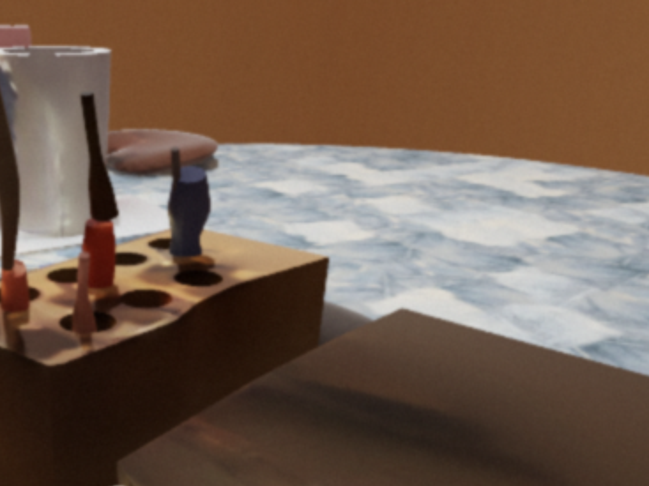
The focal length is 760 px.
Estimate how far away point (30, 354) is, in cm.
26.9
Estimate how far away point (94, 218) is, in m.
0.314
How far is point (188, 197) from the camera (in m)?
0.355
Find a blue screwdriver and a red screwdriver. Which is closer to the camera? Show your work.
Blue screwdriver: pixel (190, 205), depth ≈ 35.7 cm
Red screwdriver: pixel (98, 235), depth ≈ 32.0 cm
Comparison: 32.0 < 35.7
Closer: red screwdriver
